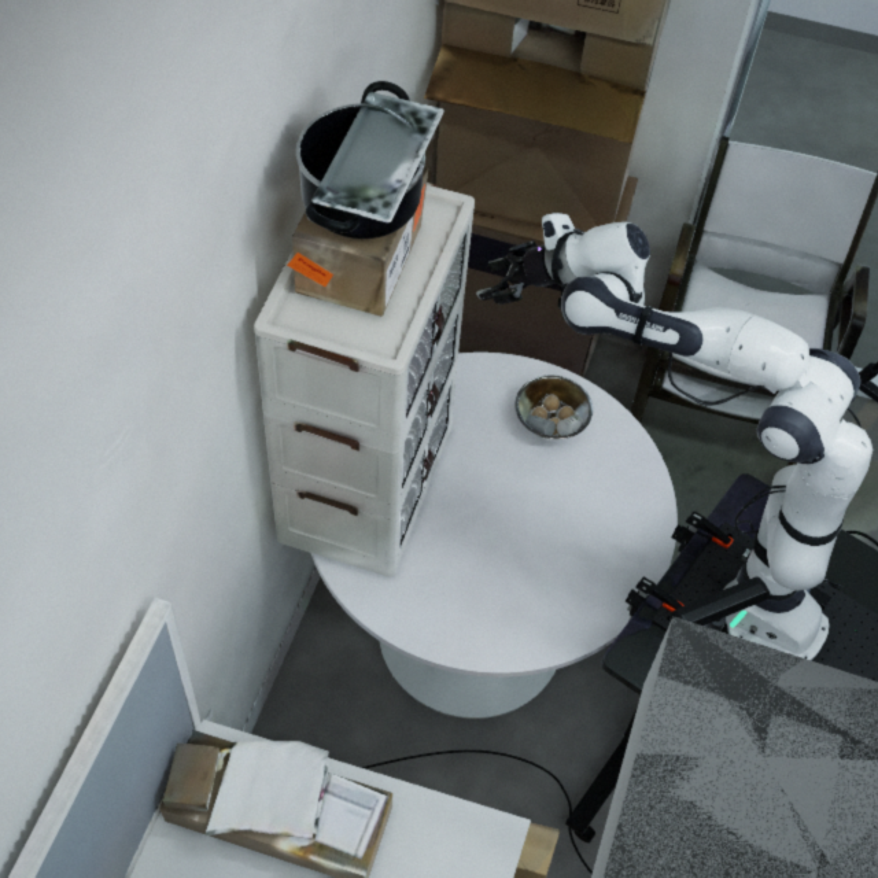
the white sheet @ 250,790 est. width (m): 0.21
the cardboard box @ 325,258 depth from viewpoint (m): 2.40
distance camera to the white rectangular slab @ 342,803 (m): 2.68
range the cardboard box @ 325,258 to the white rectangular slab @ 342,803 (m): 1.12
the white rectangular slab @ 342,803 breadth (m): 0.12
